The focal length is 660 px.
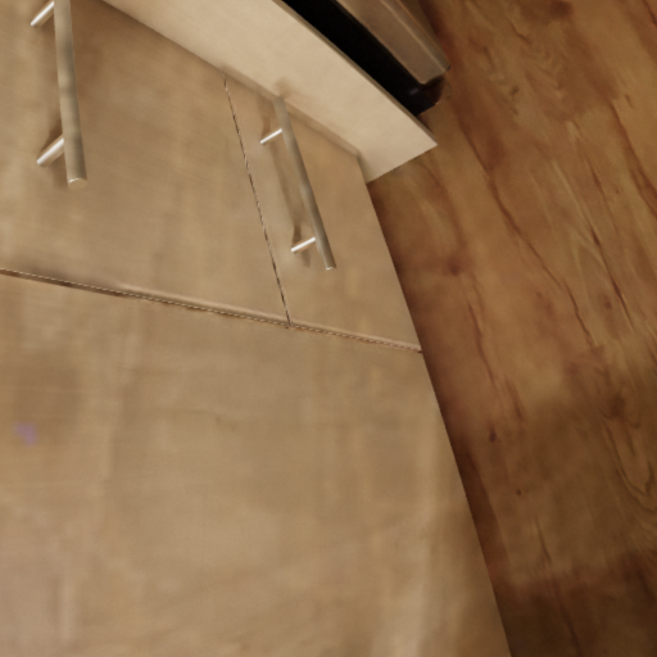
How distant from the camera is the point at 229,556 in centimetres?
39.7

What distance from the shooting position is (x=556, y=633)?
78.5 cm

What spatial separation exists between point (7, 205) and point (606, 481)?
0.745 meters

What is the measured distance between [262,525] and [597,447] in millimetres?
528

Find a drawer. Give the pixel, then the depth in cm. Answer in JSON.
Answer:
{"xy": [347, 238], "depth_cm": 76.0}

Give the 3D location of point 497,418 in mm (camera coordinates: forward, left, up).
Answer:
(865, -228, -123)

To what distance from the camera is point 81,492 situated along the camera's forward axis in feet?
1.055

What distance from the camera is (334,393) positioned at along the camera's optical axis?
0.594m

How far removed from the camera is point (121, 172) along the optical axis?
44.9 centimetres

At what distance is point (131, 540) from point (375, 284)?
1.640 feet

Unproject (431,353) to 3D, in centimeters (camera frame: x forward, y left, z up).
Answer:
(92.3, -14.6, -3.6)

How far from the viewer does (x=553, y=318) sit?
0.838 metres

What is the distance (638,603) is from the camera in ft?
2.413

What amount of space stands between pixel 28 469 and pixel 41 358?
0.063 m

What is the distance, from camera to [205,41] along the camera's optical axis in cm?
60.2
